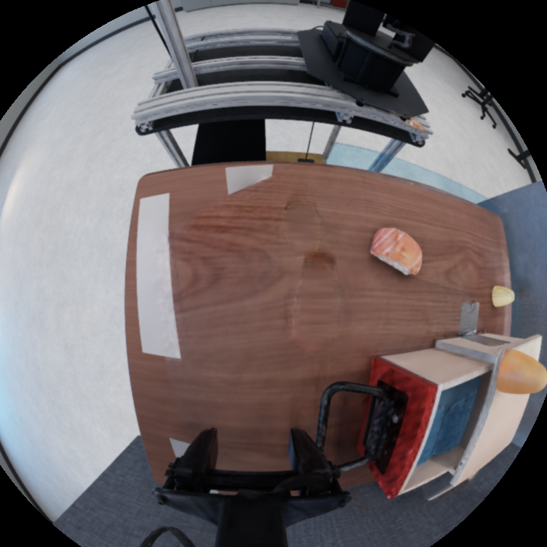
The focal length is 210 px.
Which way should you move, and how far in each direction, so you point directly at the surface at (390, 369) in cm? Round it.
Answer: 11 centimeters right and 5 centimeters up
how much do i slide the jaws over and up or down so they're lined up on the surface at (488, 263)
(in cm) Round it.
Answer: 34 centimeters right and 15 centimeters up
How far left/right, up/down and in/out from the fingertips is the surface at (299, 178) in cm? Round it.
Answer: 4 centimeters right, 22 centimeters up and 4 centimeters forward
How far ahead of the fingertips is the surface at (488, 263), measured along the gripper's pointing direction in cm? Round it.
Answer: 4 centimeters
